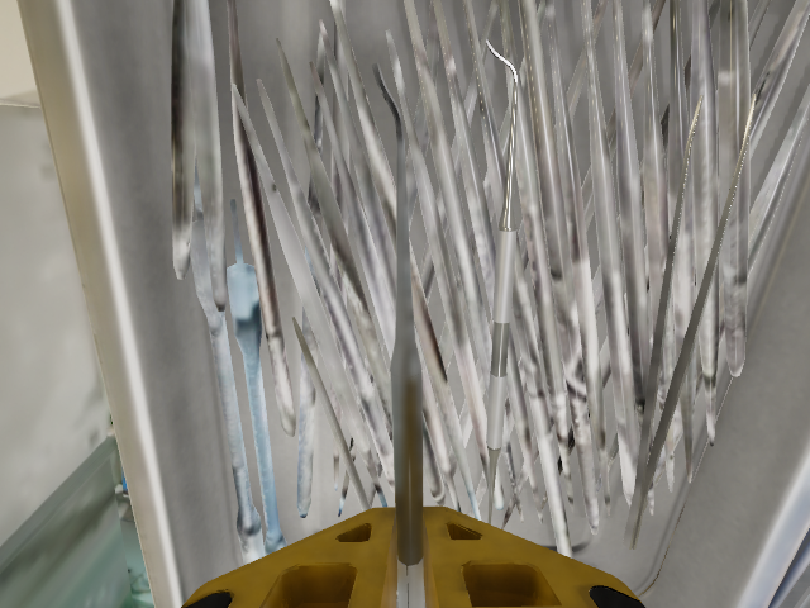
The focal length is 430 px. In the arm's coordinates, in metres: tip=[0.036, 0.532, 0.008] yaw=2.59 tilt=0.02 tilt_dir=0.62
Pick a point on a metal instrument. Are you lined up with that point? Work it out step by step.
Metal instrument: pixel (252, 217)
Going straight down, the gripper lands at: (409, 382)
Offset right in the picture ≈ -0.045 m
Offset up in the picture ≈ 0.052 m
Picture right, in the arm's axes = (cos(yaw), sin(yaw)) = (cos(2.59), sin(2.59)) = (-0.852, 0.524)
Picture up, in the arm's axes = (-sin(yaw), cos(yaw)) = (-0.524, -0.852)
Move = offset right × picture right + offset up × picture up = -0.045 × (-0.852, 0.524) + 0.052 × (-0.524, -0.852) = (0.011, -0.068) m
Goal = tip + move = (0.036, 0.532) + (0.011, -0.068) = (0.047, 0.464) m
Length of the move = √(0.011² + (-0.068)²) = 0.069 m
Lined up (within 0.02 m)? 0.069 ≥ 0.02, so no
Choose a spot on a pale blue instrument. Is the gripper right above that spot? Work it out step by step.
Pale blue instrument: pixel (218, 328)
Going straight down, the gripper lands at: (409, 382)
Offset right in the picture ≈ -0.060 m
Offset up in the picture ≈ 0.018 m
Picture right, in the arm's axes = (cos(yaw), sin(yaw)) = (cos(2.59), sin(2.59)) = (-0.852, 0.524)
Picture up, in the arm's axes = (-sin(yaw), cos(yaw)) = (-0.524, -0.852)
Move = offset right × picture right + offset up × picture up = -0.060 × (-0.852, 0.524) + 0.018 × (-0.524, -0.852) = (0.042, -0.047) m
Goal = tip + move = (0.036, 0.532) + (0.042, -0.047) = (0.078, 0.485) m
Length of the move = √(0.042² + (-0.047)²) = 0.063 m
Lined up (within 0.02 m)? 0.063 ≥ 0.02, so no
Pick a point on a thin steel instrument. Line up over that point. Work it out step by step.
Thin steel instrument: pixel (287, 234)
Going straight down, the gripper lands at: (409, 382)
Offset right in the picture ≈ -0.034 m
Offset up in the picture ≈ 0.048 m
Picture right, in the arm's axes = (cos(yaw), sin(yaw)) = (cos(2.59), sin(2.59)) = (-0.852, 0.524)
Picture up, in the arm's axes = (-sin(yaw), cos(yaw)) = (-0.524, -0.852)
Move = offset right × picture right + offset up × picture up = -0.034 × (-0.852, 0.524) + 0.048 × (-0.524, -0.852) = (0.004, -0.059) m
Goal = tip + move = (0.036, 0.532) + (0.004, -0.059) = (0.040, 0.473) m
Length of the move = √(0.004² + (-0.059)²) = 0.059 m
Lined up before the move (within 0.02 m)? 0.059 ≥ 0.02, so no
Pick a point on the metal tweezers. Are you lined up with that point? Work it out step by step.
Metal tweezers: pixel (682, 365)
Going straight down, the gripper lands at: (409, 382)
Offset right in the picture ≈ 0.082 m
Offset up in the picture ≈ 0.007 m
Picture right, in the arm's axes = (cos(yaw), sin(yaw)) = (cos(2.59), sin(2.59)) = (-0.852, 0.524)
Picture up, in the arm's axes = (-sin(yaw), cos(yaw)) = (-0.524, -0.852)
Move = offset right × picture right + offset up × picture up = 0.082 × (-0.852, 0.524) + 0.007 × (-0.524, -0.852) = (-0.074, 0.037) m
Goal = tip + move = (0.036, 0.532) + (-0.074, 0.037) = (-0.038, 0.569) m
Length of the move = √((-0.074)² + 0.037²) = 0.083 m
Lined up (within 0.02 m)? 0.083 ≥ 0.02, so no
